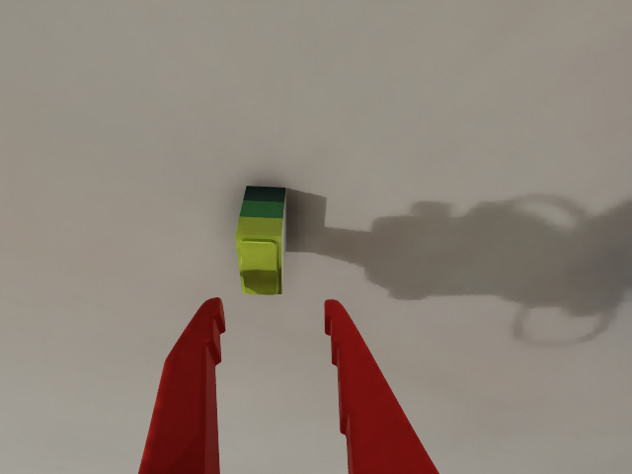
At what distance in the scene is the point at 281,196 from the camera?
0.141m

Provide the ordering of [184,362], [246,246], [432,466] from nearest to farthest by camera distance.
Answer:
[432,466] < [184,362] < [246,246]

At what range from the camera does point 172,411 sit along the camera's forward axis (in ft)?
0.294

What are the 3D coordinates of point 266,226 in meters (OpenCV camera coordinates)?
(-0.017, -0.004, 0.127)

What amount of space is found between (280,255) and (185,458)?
68mm

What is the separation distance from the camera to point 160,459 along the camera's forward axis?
8.1 centimetres

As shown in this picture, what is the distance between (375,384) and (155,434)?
0.055 meters

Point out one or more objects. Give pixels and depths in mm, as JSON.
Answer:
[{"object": "green toy brick", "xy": [259, 231], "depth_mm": 125}]

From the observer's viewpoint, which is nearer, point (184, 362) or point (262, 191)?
point (184, 362)

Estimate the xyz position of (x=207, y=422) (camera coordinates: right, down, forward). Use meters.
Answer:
(-0.027, 0.046, 0.090)

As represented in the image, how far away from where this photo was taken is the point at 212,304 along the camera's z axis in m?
0.117

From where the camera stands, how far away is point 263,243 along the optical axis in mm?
124

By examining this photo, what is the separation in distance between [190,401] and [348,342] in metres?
0.044

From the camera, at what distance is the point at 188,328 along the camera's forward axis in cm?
11.0

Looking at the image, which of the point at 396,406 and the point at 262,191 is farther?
the point at 262,191

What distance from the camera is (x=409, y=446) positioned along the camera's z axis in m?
0.082

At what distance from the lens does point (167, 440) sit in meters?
0.084

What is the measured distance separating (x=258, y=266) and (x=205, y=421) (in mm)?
55
